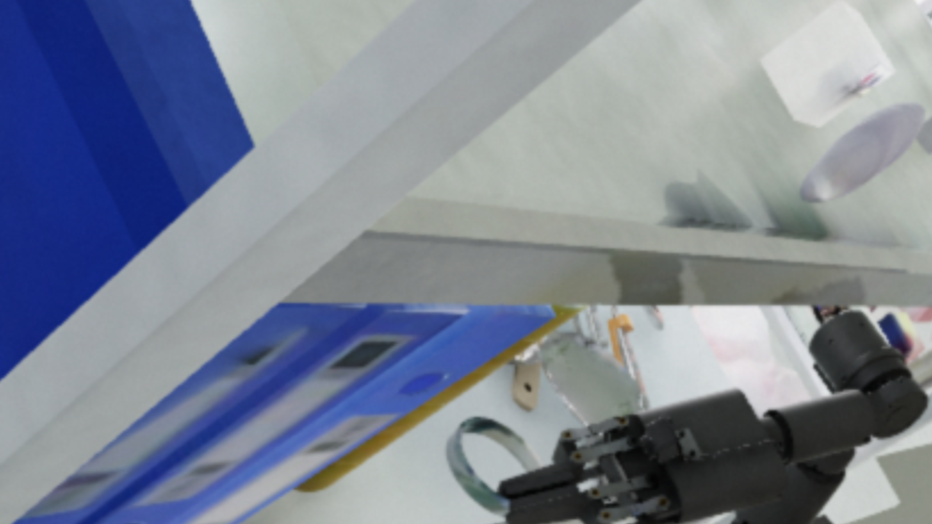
Determine whether the white cube near (848, 48) is wider than 30 millimeters. yep
How far back from the lens is the white cube near (848, 48) in mm? 906
Give me the depth of the tape roll near (468, 479). In mm, please. 986
